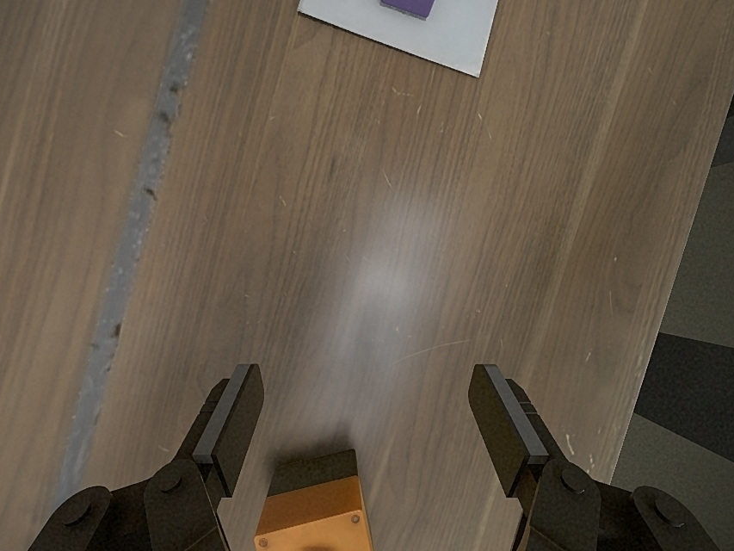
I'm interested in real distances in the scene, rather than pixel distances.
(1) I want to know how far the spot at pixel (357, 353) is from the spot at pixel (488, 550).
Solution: ~8.7 in
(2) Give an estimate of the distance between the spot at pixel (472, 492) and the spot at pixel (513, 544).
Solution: ~9.1 in
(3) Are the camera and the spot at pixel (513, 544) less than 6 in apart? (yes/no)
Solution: Yes
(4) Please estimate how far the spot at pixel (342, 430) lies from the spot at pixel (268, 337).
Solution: ~4.1 in
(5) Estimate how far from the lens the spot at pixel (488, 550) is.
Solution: ~10.7 in
